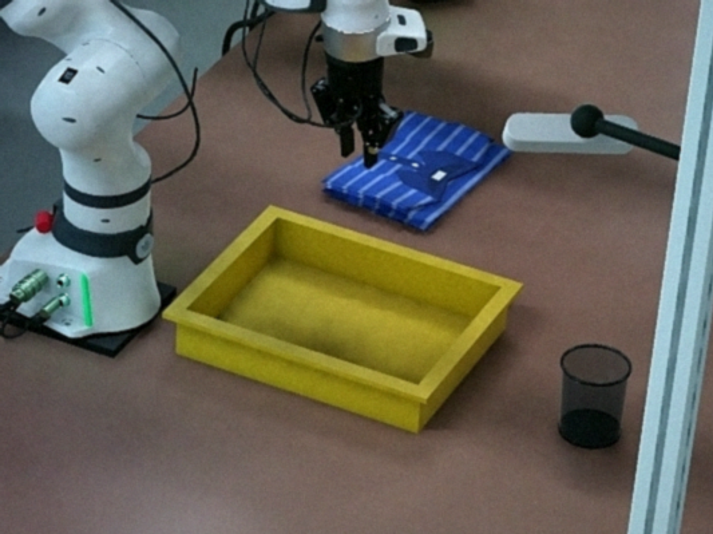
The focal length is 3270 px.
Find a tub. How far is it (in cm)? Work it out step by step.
Position in the image: (249, 304)
Opposite edges: (204, 271), (478, 361)
Apparent span = √((478 - 204)² + (361 - 271)²) = 288 px
Real span ≈ 37.5 cm
Distance = focal length × real span / apparent span = 3270 × 37.5 / 288 = 425.8 cm
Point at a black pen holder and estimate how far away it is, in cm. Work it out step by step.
Position in the image: (585, 384)
Opposite edges: (593, 449), (597, 344)
Apparent span = √((597 - 593)² + (449 - 344)²) = 105 px
Real span ≈ 13.2 cm
Distance = focal length × real span / apparent span = 3270 × 13.2 / 105 = 411.1 cm
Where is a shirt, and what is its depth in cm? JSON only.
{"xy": [444, 163], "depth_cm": 461.7}
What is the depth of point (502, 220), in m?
4.534
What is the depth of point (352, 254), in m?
4.352
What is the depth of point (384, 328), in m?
4.284
